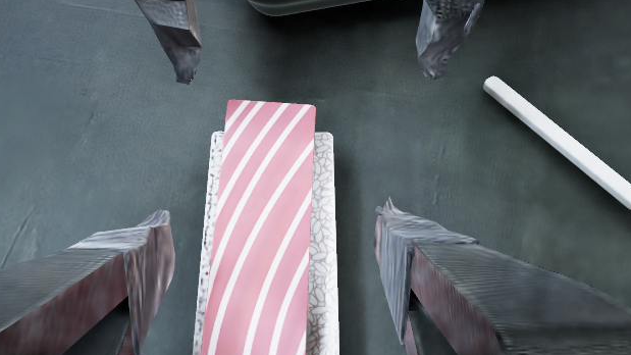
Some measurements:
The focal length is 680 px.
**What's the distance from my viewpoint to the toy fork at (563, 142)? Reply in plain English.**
That's 219 millimetres.

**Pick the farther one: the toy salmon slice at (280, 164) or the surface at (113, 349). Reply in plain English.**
Looks like the toy salmon slice at (280, 164).

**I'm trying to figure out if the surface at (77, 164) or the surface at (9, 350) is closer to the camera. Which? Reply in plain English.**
Pretty sure it's the surface at (9, 350).

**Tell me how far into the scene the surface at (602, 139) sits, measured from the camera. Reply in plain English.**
Its depth is about 228 millimetres.

